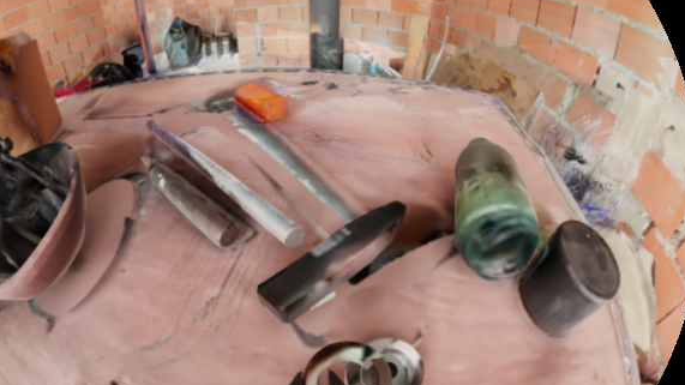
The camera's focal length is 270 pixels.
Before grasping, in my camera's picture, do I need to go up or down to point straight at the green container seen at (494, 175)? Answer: Up.
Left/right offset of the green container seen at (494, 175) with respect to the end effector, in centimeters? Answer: Right: 12 centimetres.
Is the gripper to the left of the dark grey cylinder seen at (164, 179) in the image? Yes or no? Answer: No.
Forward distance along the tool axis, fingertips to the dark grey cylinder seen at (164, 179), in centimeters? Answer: Approximately 10 centimetres.
